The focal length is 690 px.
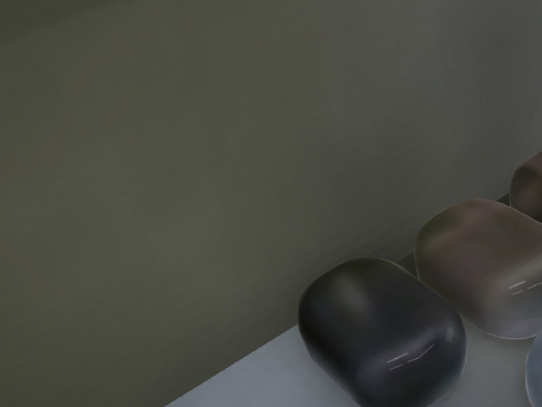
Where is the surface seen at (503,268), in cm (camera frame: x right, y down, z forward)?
(15.1, 4.2, 45.1)

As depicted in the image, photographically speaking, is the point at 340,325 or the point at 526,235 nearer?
the point at 340,325

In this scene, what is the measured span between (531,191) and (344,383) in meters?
0.210

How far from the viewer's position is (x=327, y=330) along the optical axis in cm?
44.2

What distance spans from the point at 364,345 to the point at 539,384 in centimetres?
10.1

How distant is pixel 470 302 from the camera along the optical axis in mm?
459

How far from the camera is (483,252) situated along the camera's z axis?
1.527ft

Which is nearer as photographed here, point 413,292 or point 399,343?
point 399,343

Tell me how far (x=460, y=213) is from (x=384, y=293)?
0.313 ft

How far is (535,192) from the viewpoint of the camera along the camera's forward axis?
515 millimetres

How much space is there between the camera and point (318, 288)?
1.538 ft

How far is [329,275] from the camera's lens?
0.476 metres

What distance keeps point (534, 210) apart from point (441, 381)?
6.69 inches

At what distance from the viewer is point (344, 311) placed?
0.446 m

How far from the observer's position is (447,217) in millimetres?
501

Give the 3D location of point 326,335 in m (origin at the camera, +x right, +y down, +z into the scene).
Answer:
(0.035, 0.084, 0.442)

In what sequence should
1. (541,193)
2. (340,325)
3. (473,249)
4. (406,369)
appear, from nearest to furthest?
(406,369)
(340,325)
(473,249)
(541,193)
